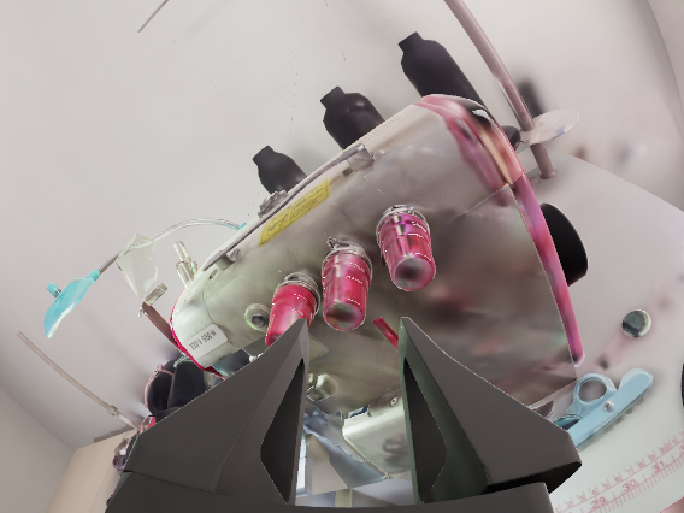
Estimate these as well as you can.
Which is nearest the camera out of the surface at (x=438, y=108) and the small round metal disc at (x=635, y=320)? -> surface at (x=438, y=108)
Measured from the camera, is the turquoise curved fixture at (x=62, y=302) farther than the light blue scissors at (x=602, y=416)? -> yes
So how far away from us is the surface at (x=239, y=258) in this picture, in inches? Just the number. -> 7.8
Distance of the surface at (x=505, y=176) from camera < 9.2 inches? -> yes
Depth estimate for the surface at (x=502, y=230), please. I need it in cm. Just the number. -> 15.6
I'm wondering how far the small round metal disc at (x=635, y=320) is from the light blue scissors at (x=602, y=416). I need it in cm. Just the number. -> 9.8
